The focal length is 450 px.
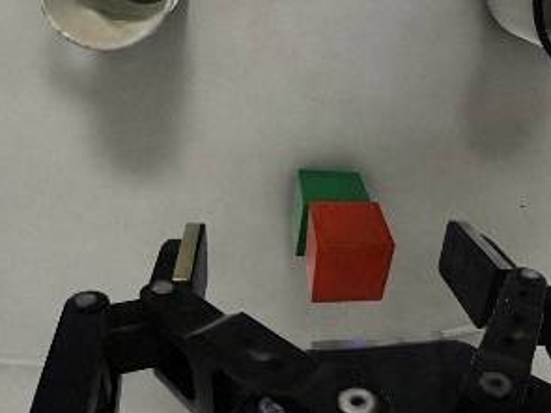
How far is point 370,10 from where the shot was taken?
0.29 m

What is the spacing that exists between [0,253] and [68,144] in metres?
0.16

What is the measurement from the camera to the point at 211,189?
36.4 cm

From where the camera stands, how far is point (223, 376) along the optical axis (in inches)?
3.56

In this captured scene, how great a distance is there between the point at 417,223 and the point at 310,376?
0.34m

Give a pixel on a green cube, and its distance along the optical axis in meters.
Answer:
(331, 191), 0.330 meters

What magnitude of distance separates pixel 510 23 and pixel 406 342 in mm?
268

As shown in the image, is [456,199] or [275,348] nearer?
[275,348]

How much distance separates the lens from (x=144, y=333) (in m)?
0.10

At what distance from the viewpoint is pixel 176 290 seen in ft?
0.35

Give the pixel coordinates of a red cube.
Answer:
[352, 236]

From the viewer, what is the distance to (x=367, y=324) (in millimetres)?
462

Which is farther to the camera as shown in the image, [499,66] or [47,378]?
[499,66]

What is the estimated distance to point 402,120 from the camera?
0.34 metres

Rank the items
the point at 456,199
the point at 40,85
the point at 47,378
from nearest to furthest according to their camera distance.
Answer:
the point at 47,378 < the point at 40,85 < the point at 456,199

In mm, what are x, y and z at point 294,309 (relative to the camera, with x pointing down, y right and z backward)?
(102, 19, -444)

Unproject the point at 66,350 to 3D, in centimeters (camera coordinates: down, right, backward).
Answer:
(3.0, -4.3, -8.4)

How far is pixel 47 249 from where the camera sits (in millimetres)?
394

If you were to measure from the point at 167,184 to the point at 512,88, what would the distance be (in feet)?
0.96
